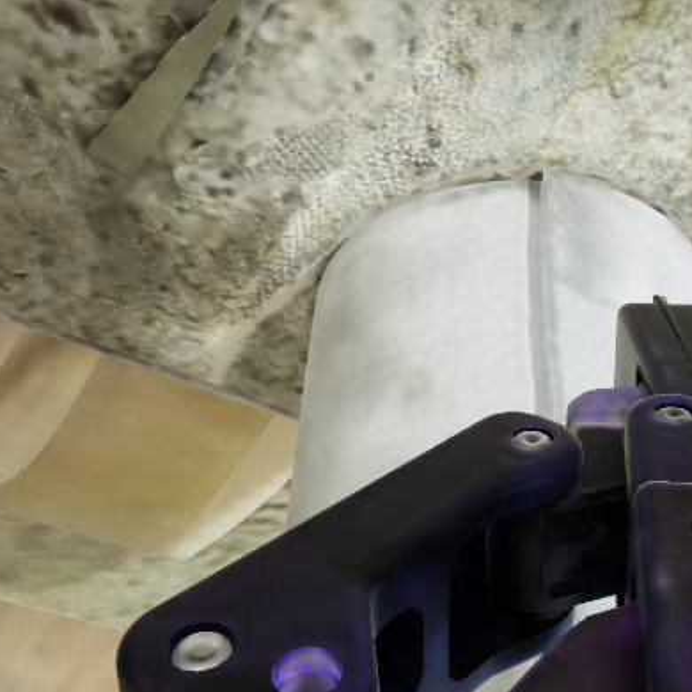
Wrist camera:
Relative to the camera, is the spot at (x=574, y=574) farther off than the spot at (x=185, y=229)? Answer yes or no.
Answer:
no
Which of the spot at (x=192, y=675) and the spot at (x=7, y=451) is at the greater distance from the camera?
Answer:
spot at (x=7, y=451)
Please give distance of the spot at (x=185, y=229) from the spot at (x=192, y=675). Measure in metres.
Answer:
0.249
Estimate depth: the spot at (x=233, y=666). Measure in metres.
Answer:
0.087
Determine the distance from the spot at (x=233, y=666) to the spot at (x=574, y=574). Measure in metres.
Answer:
0.049
For this image, determine the depth of the spot at (x=435, y=171). Measure in metres.
Answer:
0.298
Where along the depth axis is the spot at (x=568, y=300), counting from the camera, in metres?
Answer:
0.263
